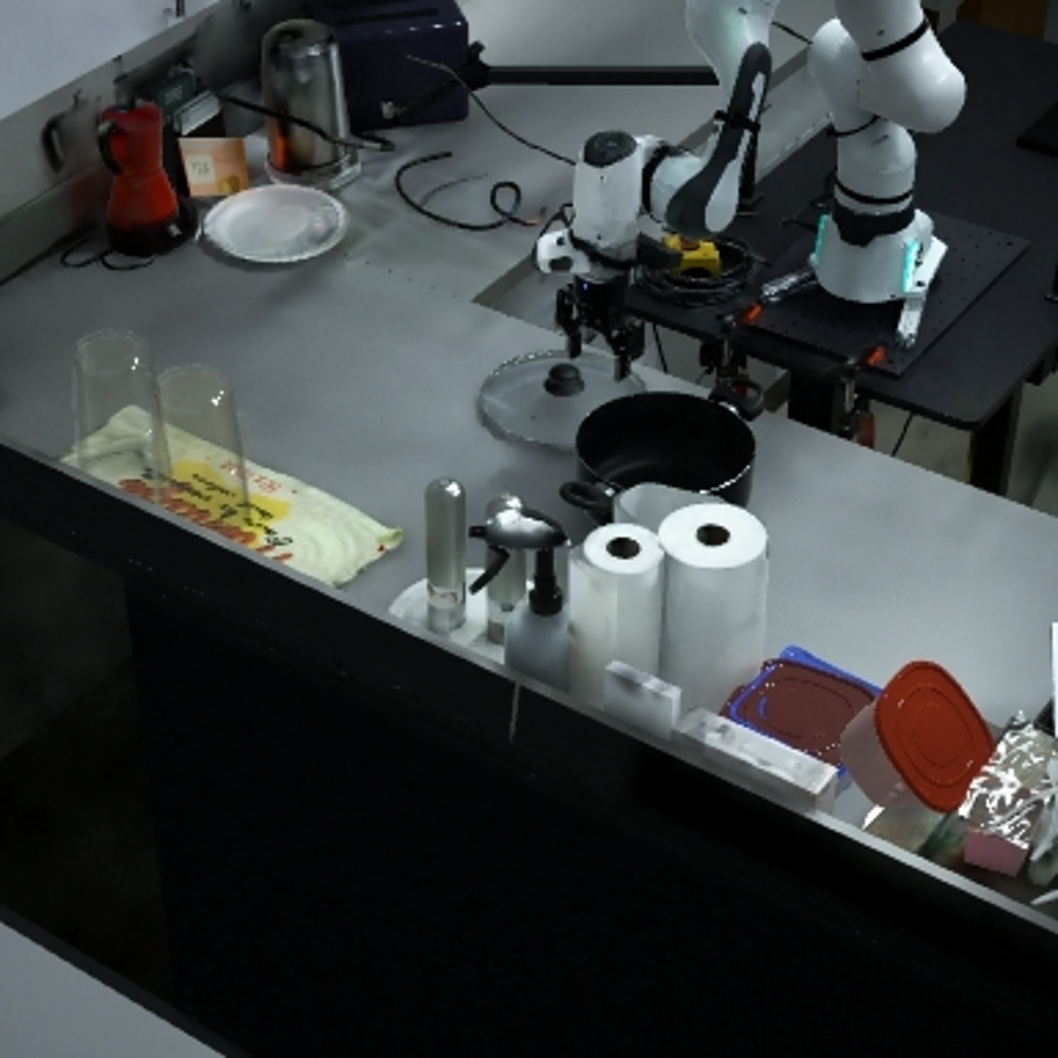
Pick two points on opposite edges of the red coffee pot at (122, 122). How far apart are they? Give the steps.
Actual size ≈ 21.5 cm
Edge pixels: (126, 96), (145, 230)
Size in the image = √((145 - 126)² + (230 - 96)²) = 135 px
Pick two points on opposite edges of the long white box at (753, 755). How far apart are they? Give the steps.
Actual size ≈ 19.5 cm
Edge pixels: (677, 721), (834, 792)
Size in the image = √((834 - 677)² + (792 - 721)²) = 172 px
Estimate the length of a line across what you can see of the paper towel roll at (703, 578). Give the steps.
Actual size ≈ 24.7 cm
Edge pixels: (680, 490), (734, 691)
Size in the image = √((734 - 680)² + (691 - 490)²) = 208 px
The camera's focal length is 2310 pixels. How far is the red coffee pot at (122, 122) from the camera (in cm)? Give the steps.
Distance from the camera = focal length · actual size / size in the image = 2310 · 21.5 / 135 = 367.9 cm
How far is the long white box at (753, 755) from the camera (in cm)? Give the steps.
Distance from the camera = focal length · actual size / size in the image = 2310 · 19.5 / 172 = 261.9 cm
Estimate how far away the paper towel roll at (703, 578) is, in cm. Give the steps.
Distance from the camera = focal length · actual size / size in the image = 2310 · 24.7 / 208 = 274.3 cm
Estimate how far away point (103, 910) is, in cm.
382.5
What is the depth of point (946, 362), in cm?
337.3
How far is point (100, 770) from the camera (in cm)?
409.1
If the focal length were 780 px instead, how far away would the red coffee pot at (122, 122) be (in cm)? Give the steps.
Distance from the camera = focal length · actual size / size in the image = 780 · 21.5 / 135 = 124.2 cm
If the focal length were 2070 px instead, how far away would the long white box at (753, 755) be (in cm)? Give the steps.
Distance from the camera = focal length · actual size / size in the image = 2070 · 19.5 / 172 = 234.7 cm
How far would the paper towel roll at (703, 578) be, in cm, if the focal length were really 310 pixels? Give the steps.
Distance from the camera = focal length · actual size / size in the image = 310 · 24.7 / 208 = 36.8 cm
